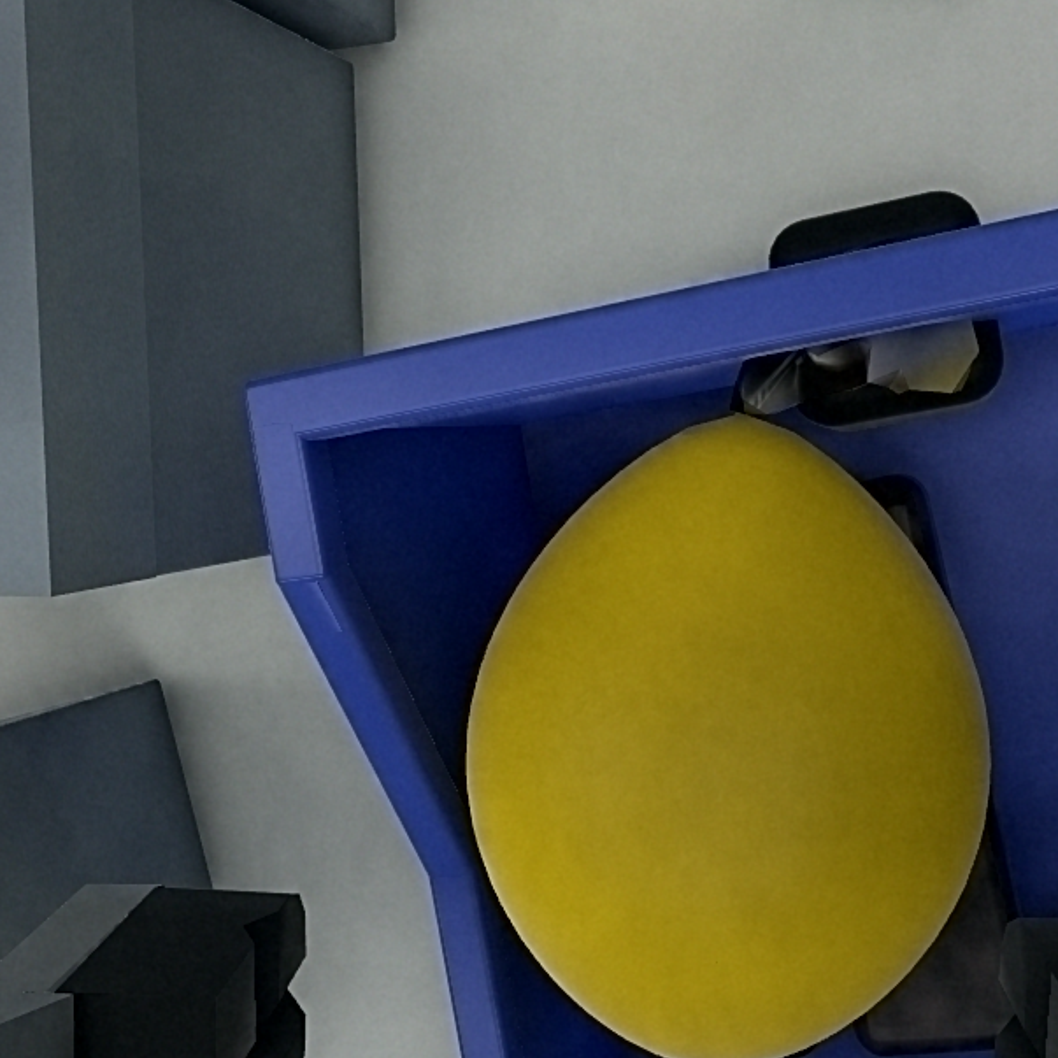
the yellow lemon @ (823, 785) width, estimated ... 2.6 inches
camera-to-yellow lemon @ (823, 785) distance ... 5.1 inches
